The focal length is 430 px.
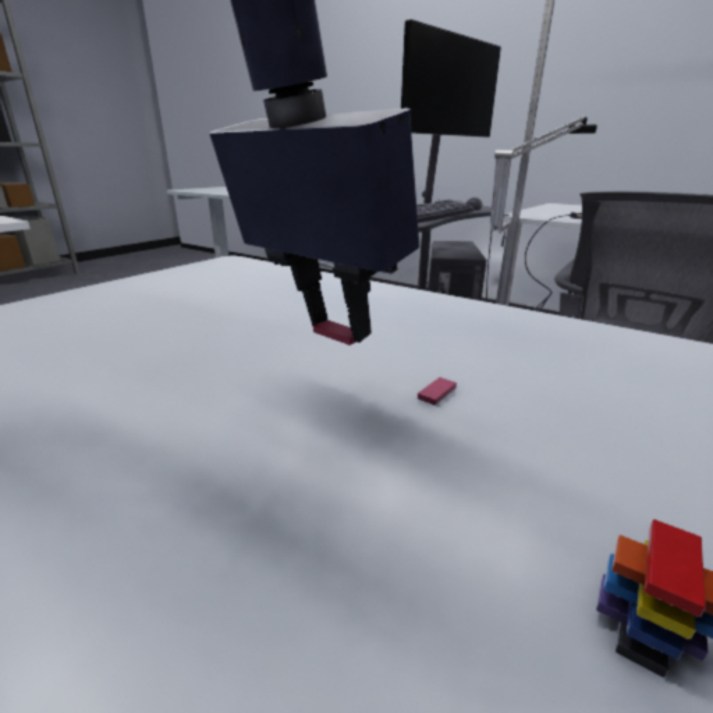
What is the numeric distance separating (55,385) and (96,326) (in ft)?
0.543

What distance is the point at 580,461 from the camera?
32.8cm

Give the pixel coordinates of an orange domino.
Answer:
[628, 560]

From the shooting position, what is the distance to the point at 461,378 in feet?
1.473

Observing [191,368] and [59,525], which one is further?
[191,368]

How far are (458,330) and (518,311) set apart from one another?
134 millimetres

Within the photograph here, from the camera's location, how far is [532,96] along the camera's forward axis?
148.1 cm

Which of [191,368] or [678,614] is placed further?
[191,368]

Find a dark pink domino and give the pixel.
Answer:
(329, 330)

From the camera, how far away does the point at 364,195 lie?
24.6 centimetres

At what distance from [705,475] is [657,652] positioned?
6.87 inches

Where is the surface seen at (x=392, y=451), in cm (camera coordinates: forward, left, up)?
(33.6, -2.8, -7.4)

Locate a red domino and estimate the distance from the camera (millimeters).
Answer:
(663, 577), 182 millimeters

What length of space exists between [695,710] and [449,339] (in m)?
0.402

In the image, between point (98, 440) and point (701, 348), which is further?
point (701, 348)

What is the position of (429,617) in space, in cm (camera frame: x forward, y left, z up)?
(21.6, -3.6, -13.0)

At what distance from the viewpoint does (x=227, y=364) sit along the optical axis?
473 mm

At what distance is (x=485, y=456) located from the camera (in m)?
0.333

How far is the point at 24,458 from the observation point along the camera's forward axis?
0.324 meters

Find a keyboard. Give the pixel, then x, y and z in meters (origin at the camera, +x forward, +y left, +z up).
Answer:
(439, 209), at (1.532, -0.293, 0.520)

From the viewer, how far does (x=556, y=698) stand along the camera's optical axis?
0.605 feet
